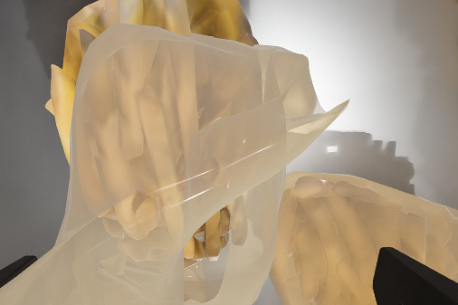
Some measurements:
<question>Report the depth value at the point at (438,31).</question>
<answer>168 mm</answer>
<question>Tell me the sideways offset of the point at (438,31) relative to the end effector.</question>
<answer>90 mm to the right</answer>
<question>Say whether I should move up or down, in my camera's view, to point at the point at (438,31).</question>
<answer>up</answer>
